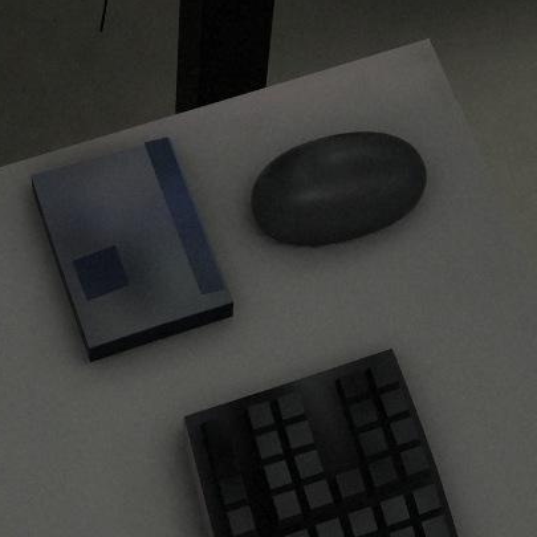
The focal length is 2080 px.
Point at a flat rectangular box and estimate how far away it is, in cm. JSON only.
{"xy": [97, 222], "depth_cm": 109.2}
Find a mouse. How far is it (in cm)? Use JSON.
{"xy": [341, 186], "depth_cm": 108.5}
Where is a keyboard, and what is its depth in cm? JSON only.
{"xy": [318, 455], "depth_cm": 102.4}
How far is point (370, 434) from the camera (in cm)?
102.4
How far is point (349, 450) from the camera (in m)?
1.027
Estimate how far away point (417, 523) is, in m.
1.007
